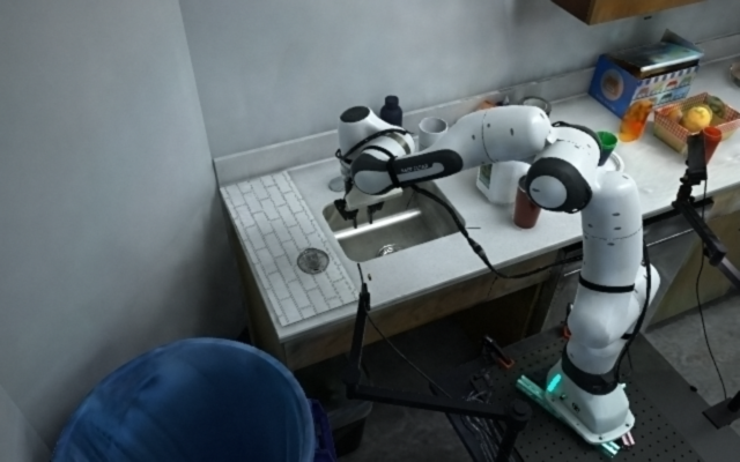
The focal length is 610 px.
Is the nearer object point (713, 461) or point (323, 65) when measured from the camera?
point (713, 461)

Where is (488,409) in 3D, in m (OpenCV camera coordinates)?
(0.217, 0.326, 1.119)

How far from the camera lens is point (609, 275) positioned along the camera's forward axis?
1.20m

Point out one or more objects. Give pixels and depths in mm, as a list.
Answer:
- white mat (278, 222): 1798 mm

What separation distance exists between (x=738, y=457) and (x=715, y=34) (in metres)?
1.74

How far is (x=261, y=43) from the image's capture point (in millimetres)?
1675

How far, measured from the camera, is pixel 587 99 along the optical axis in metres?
2.31

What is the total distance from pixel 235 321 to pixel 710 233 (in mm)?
1621

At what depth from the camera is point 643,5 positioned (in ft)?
5.54

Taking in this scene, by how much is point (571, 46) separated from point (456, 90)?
465mm

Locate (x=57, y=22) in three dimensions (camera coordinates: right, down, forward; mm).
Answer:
(-612, -409, 1200)

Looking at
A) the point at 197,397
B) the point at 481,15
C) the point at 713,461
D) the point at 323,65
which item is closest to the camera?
the point at 713,461

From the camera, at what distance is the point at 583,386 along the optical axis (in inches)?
55.54

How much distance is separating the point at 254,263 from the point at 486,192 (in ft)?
2.40

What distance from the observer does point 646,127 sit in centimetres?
218.5

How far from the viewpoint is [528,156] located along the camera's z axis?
1.19 meters

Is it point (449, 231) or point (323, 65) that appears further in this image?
point (449, 231)

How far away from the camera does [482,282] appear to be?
1.78 metres
